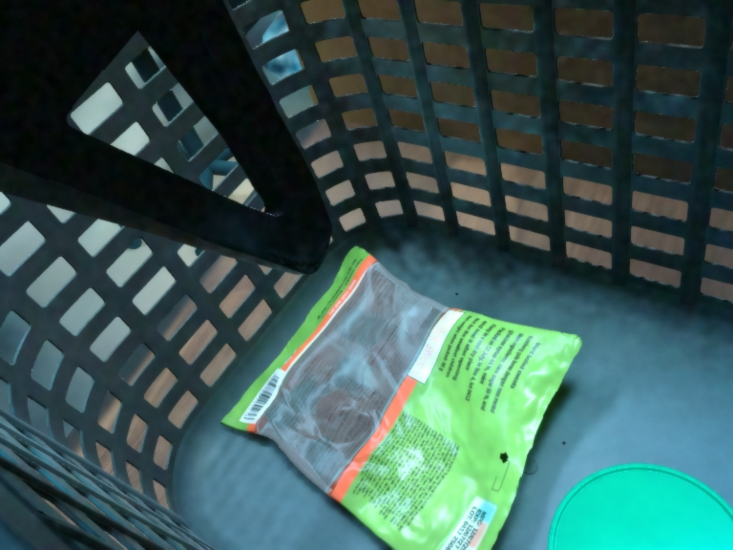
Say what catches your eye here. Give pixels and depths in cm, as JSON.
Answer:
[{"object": "green packet", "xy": [428, 426], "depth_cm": 36.2}]

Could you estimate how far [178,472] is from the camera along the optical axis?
15.26 inches

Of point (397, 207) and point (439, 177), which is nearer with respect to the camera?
point (439, 177)

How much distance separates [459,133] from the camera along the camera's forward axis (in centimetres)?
55.6

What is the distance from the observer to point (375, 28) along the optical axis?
36.1cm

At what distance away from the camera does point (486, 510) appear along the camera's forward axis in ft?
1.063

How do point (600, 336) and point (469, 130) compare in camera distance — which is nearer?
point (600, 336)

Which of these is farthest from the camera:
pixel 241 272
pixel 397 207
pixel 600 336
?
pixel 397 207

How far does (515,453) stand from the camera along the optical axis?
1.085 ft

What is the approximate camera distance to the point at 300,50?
0.382m

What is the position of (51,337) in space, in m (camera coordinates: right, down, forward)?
(-0.146, 0.029, 0.322)

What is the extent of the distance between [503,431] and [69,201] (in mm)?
262

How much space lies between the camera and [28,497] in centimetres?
13.6

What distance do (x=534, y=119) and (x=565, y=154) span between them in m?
0.180

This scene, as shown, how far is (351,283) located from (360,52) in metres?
0.136

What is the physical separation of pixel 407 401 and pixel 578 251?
165 millimetres

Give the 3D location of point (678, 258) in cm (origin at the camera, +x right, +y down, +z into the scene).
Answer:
(15.5, -0.8, 34.6)

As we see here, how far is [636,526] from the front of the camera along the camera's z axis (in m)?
0.234
